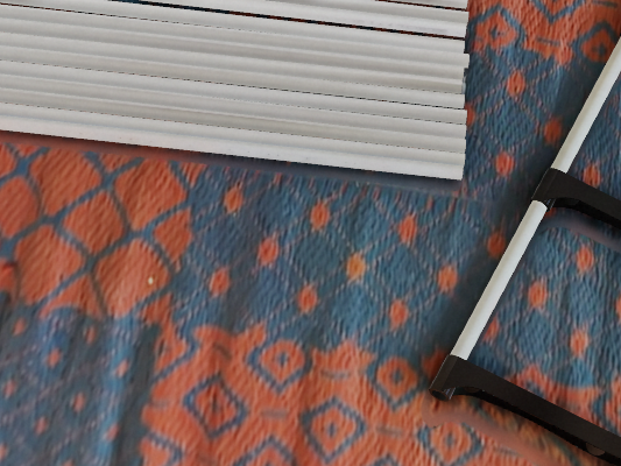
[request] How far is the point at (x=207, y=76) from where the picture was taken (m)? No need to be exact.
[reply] 1.8 metres
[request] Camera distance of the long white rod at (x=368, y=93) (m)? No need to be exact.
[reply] 1.8 metres
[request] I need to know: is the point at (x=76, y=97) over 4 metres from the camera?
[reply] No
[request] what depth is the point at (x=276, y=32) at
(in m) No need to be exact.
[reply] 1.8 metres
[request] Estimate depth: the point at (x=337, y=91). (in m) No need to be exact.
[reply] 1.8 metres
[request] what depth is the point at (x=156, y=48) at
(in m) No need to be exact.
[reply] 1.8 metres
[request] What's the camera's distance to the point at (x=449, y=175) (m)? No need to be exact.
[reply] 1.8 metres
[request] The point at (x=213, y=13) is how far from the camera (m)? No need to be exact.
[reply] 1.8 metres
